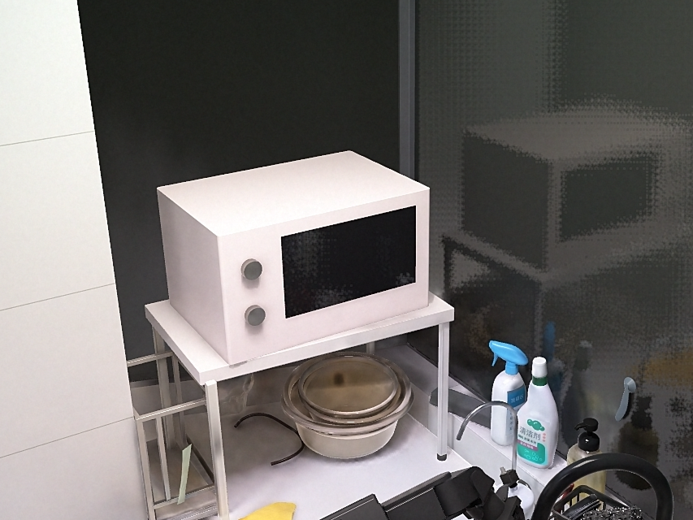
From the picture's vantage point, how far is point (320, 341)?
1973 mm

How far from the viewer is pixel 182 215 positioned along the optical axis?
1.934 meters

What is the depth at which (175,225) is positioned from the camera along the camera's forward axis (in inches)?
78.20

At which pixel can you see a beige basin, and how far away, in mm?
(356, 380), 2412 mm

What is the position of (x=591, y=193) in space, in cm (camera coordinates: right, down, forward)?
(47.7, -12.9, 181.8)

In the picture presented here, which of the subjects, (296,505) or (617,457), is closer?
(617,457)

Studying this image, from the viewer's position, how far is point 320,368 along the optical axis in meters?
2.388

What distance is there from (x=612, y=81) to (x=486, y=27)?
37.9cm

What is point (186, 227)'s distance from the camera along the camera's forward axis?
75.90 inches

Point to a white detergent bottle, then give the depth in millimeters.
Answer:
(539,414), 1997 millimeters

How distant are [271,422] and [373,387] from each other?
11.14 inches

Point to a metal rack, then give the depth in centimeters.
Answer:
[141, 436], 193.9 centimeters

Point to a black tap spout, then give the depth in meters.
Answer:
(662, 491), 1.521 meters

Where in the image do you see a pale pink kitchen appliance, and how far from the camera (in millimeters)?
[320, 279], 1929 millimeters

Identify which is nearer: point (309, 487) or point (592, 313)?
point (592, 313)

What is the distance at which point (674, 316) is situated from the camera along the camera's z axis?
1.698 metres

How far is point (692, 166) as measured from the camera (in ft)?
5.204

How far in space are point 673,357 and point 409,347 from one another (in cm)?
95.8

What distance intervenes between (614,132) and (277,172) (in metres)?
0.765

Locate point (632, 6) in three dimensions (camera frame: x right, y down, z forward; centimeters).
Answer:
(49.9, -44.1, 162.4)

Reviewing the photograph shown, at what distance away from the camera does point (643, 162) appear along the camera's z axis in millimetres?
1681

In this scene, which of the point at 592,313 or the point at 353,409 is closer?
the point at 592,313
